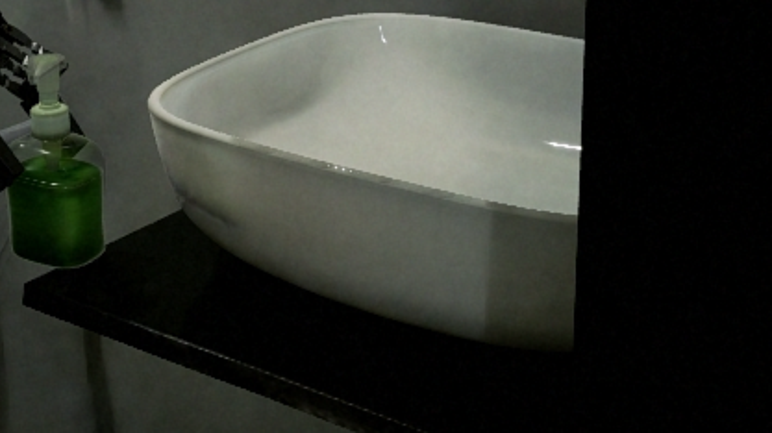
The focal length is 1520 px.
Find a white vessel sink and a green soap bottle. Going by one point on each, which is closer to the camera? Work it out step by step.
White vessel sink: at (439, 117), depth ≈ 126.3 cm
Green soap bottle: at (54, 219), depth ≈ 105.3 cm
Compare the depths: 105.3 < 126.3
Answer: green soap bottle
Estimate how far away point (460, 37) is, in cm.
127.1
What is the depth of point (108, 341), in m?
1.779
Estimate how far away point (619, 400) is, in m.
0.654
